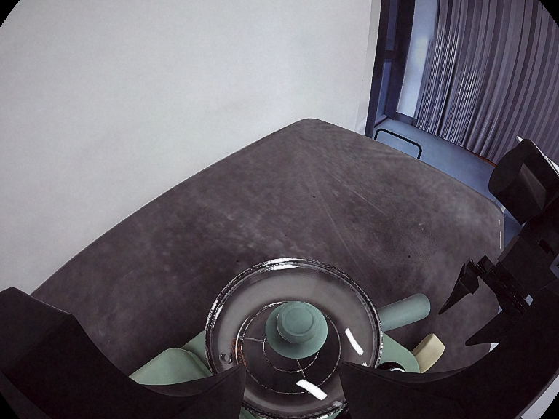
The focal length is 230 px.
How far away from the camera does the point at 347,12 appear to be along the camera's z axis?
669 millimetres

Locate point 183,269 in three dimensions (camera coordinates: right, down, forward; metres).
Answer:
(-0.171, 0.107, 0.378)

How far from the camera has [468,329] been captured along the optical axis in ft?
0.891

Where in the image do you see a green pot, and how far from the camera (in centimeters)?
(400, 310), 20.4 centimeters

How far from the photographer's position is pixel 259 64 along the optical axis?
55.0cm

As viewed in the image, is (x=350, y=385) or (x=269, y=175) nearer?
(x=350, y=385)

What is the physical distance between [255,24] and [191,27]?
0.614 feet

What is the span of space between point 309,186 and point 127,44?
0.505m

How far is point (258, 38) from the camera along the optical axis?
1.625ft

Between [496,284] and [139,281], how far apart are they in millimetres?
513

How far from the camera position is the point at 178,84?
419 millimetres

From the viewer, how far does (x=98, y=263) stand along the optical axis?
14.65 inches

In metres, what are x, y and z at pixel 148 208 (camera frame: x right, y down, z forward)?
(-0.313, -0.003, 0.487)

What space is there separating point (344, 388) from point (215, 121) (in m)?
0.596

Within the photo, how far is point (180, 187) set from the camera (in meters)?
0.540

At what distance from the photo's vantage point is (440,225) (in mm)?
444

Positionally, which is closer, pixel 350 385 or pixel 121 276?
pixel 350 385

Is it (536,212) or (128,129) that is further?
(128,129)
